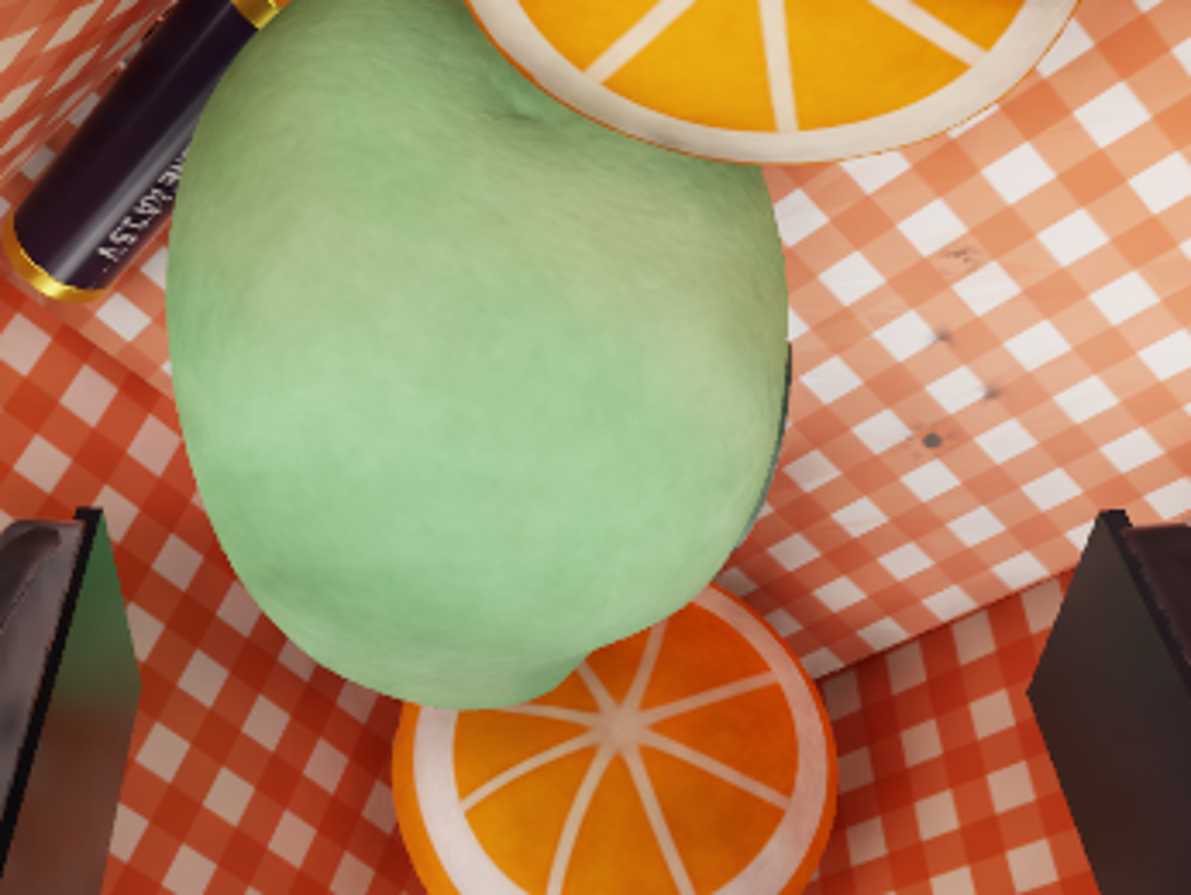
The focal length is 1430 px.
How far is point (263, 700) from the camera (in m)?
0.187
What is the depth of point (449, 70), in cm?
12.7
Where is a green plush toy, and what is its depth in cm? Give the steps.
Position in the image: (394, 432)
Opposite edges: (175, 198), (746, 538)
Apparent size = sqrt((746 - 175)^2 + (538 - 198)^2) = 665 px
Real size ≈ 5.8 cm
Depth = focal length * real size / apparent size = 1430 * 5.8 / 665 = 12.5 cm
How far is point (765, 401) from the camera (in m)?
0.120
